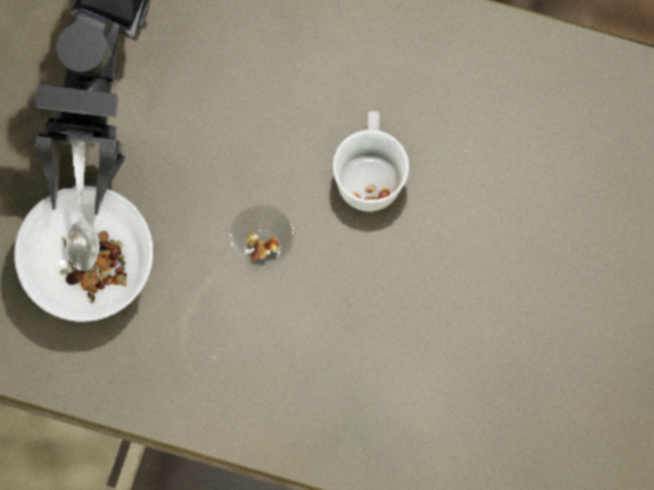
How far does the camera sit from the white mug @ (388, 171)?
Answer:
About 12.6 feet from the camera.
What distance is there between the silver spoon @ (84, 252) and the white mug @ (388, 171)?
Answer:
1.2 feet or so.
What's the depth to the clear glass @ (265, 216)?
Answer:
Somewhere near 12.4 feet.
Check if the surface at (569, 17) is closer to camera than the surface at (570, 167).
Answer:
No
